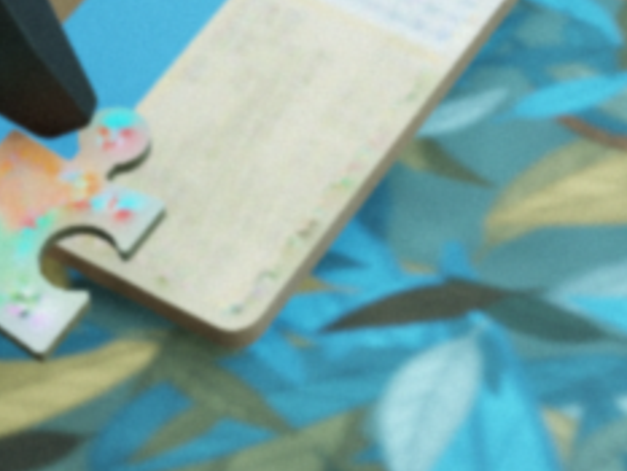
what depth is pixel <372, 146> at
Report lengths in centimeters. Format: JSON Answer: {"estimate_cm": 36.9}
So is pixel <394, 429> further from the camera than 69 centimetres, would you say? Format: JSON Answer: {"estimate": false}
At what distance from the camera does pixel <539, 316> appear, in centimeters? Format: JSON Answer: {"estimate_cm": 35.5}
distance pixel <372, 146> and pixel <539, 316>
Report lengths in centimeters. Format: JSON Answer: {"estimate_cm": 4.0}
what depth is pixel <386, 351> at
Report lengths in centimeters. Format: JSON Answer: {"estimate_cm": 35.2}
